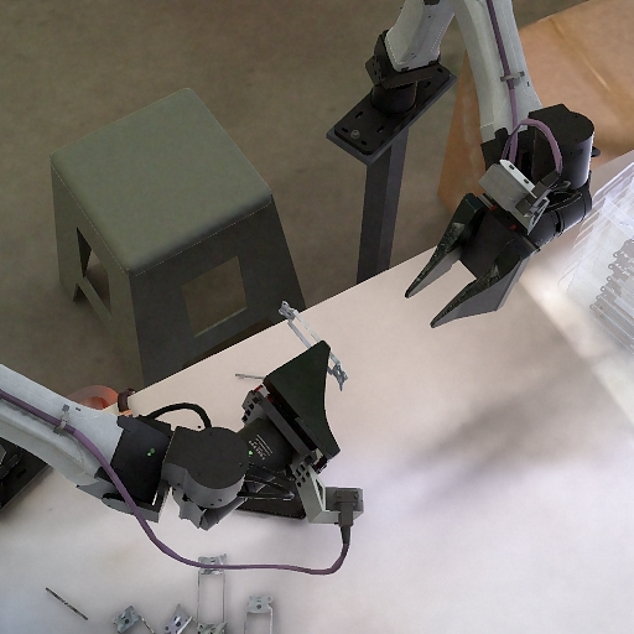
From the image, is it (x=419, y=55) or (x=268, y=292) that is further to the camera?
(x=268, y=292)

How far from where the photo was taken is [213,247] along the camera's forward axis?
1.84m

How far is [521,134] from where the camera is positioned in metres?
1.13

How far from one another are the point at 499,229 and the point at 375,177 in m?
0.68

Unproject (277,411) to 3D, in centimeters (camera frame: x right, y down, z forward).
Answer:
(-3.7, 9.0, 100.9)

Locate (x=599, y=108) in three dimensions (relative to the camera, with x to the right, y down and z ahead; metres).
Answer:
(0.511, -0.377, 1.918)

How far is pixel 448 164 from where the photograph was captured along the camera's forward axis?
226.9cm

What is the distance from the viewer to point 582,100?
1.93 meters

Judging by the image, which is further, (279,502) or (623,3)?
(623,3)

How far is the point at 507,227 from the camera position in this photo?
3.375ft

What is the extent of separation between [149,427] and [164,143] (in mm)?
976

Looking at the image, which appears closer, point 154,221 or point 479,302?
point 479,302

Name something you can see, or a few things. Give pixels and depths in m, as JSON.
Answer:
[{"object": "metal bracket", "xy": [289, 318], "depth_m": 1.099}, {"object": "seat", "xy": [161, 185], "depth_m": 1.824}]

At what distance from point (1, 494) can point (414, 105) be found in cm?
78.3

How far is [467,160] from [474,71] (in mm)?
1027

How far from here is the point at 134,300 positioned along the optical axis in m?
1.82

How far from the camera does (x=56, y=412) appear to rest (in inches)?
36.83

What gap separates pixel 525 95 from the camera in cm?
113.3
